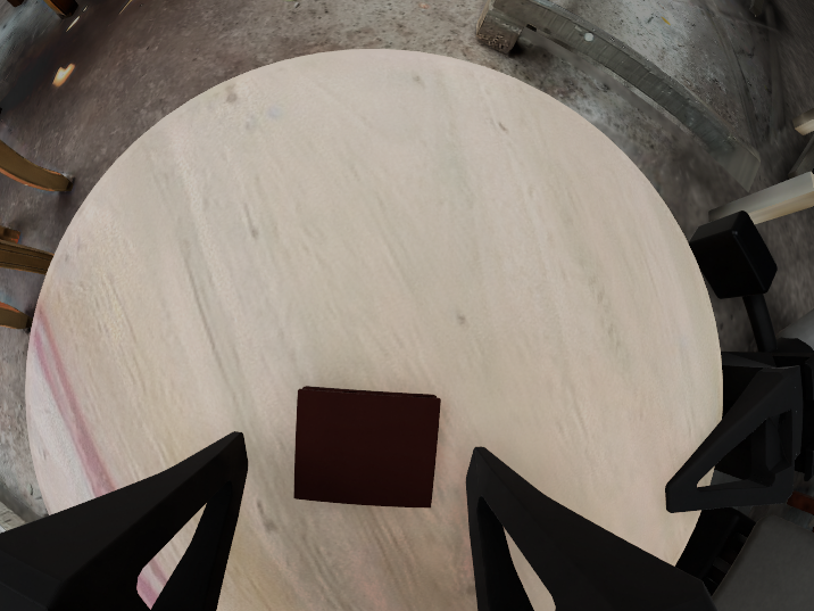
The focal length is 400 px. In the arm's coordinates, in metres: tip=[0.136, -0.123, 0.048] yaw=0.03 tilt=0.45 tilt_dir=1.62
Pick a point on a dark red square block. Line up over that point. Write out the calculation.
Dark red square block: at (334, 439)
Going straight down, the gripper lands at: (358, 451)
Offset right in the image: about -0.008 m
Offset up in the image: about 0.003 m
Image right, in the arm's axes = (cos(yaw), sin(yaw)) = (cos(0.03), sin(0.03)) = (1.000, 0.030)
Image up, in the arm's axes = (-sin(yaw), cos(yaw)) = (-0.030, 1.000)
Move = offset right * image right + offset up * image up = -0.008 * (1.000, 0.030) + 0.003 * (-0.030, 1.000) = (-0.008, 0.003) m
New position = tip + move = (0.136, -0.123) + (-0.008, 0.003) = (0.128, -0.120) m
Length of the move = sqrt((-0.008)^2 + 0.003^2) = 0.009 m
Lined up before the move (within 0.02 m)? 0.009 < 0.02, so yes
